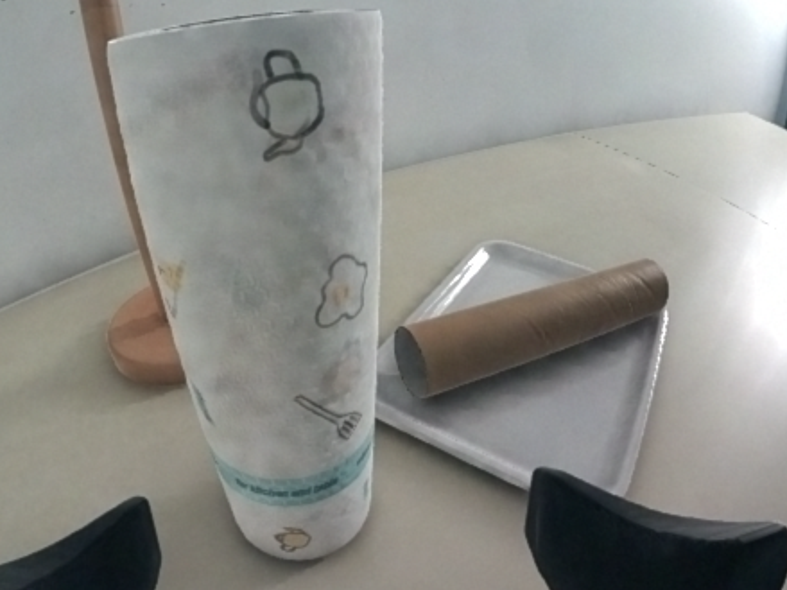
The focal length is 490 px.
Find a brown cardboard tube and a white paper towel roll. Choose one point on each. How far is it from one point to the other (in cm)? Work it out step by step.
Brown cardboard tube: pixel (644, 293), depth: about 33.8 cm
White paper towel roll: pixel (291, 165), depth: about 11.5 cm
Difference across the image: about 26.4 cm
Depth difference = 33.8 - 11.5 = 22.3 cm
Distance = sqrt(difference across the image^2 + depth difference^2) = sqrt(26.4^2 + 22.3^2) = 34.6 cm
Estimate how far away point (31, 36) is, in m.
0.333
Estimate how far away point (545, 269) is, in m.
0.435
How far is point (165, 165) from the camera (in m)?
0.115
